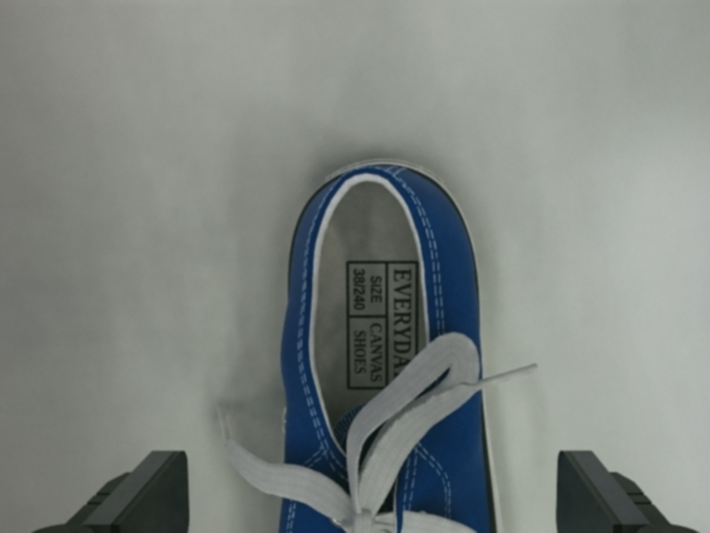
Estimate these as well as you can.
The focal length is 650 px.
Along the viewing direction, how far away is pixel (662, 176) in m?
0.237
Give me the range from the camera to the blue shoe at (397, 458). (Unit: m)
0.176
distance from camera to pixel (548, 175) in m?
0.239
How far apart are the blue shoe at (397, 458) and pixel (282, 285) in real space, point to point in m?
0.094
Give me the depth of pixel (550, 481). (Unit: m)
0.250
